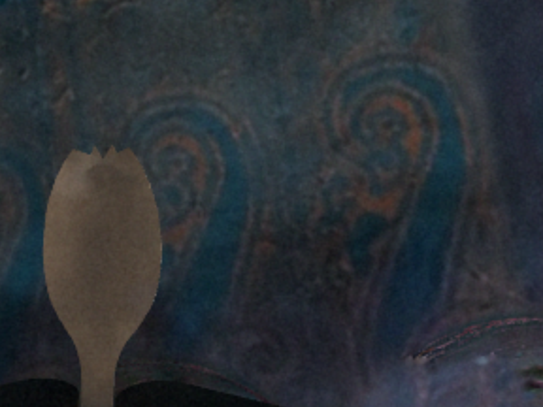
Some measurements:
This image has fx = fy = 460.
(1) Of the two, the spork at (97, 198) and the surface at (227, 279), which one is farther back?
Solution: the surface at (227, 279)
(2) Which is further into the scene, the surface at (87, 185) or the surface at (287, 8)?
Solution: the surface at (287, 8)
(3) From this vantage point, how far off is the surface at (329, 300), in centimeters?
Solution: 22.9 centimeters
